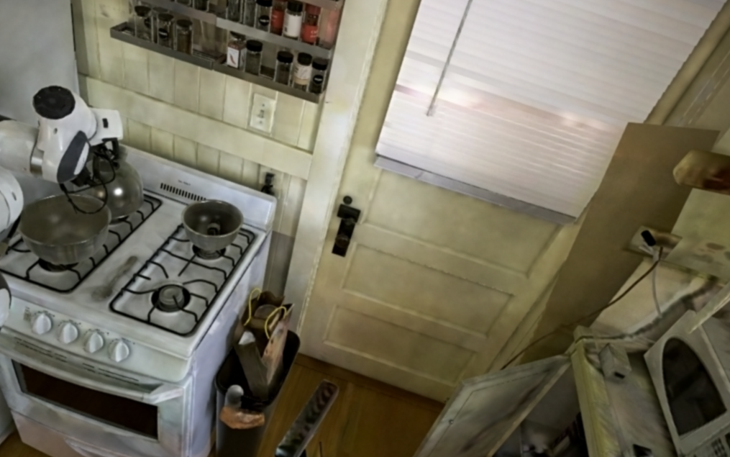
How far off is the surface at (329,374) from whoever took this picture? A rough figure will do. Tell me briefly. The distance from the camera to the surface at (329,374) is 2.3 m.
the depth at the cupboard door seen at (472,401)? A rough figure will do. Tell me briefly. In camera coordinates, the cupboard door seen at (472,401) has a depth of 1.6 m.
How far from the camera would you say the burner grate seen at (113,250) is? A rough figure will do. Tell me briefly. Measured from the camera, the burner grate seen at (113,250) is 1.4 m away.
